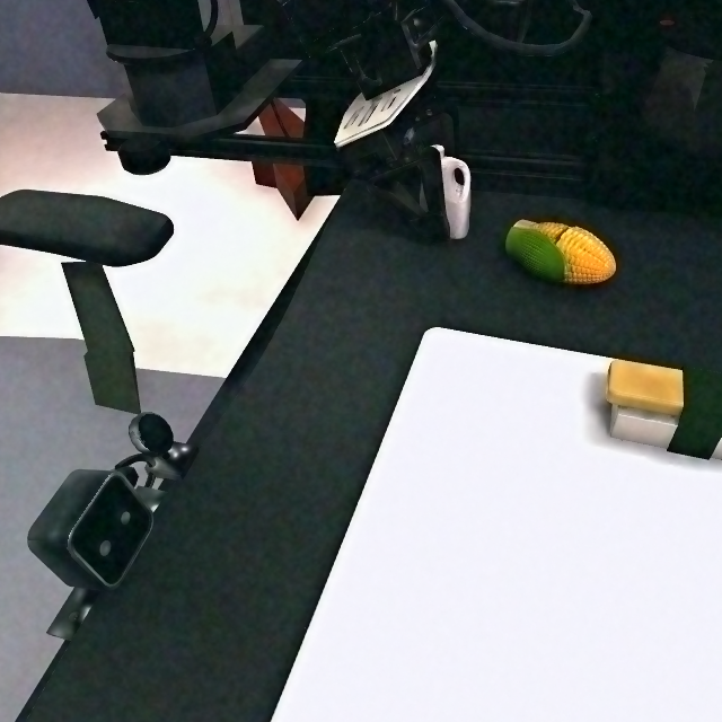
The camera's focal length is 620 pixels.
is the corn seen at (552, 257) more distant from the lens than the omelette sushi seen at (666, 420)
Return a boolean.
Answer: true
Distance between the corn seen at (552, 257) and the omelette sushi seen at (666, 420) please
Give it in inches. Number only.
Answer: 5.9
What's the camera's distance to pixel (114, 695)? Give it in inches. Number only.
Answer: 10.6
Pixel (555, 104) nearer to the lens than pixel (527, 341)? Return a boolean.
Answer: false
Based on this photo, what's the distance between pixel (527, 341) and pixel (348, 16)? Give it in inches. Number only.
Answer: 9.5
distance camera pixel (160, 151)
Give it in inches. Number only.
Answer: 24.6
